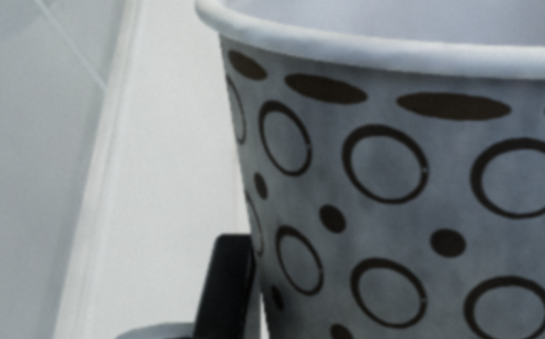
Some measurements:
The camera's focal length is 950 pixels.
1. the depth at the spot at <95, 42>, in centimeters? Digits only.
50
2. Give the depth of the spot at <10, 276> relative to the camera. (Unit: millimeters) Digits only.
334
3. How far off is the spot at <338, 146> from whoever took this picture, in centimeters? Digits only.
11
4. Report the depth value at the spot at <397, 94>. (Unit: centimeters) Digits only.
11
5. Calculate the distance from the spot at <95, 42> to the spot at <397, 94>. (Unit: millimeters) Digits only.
417
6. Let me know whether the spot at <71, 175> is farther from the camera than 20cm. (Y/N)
Y.
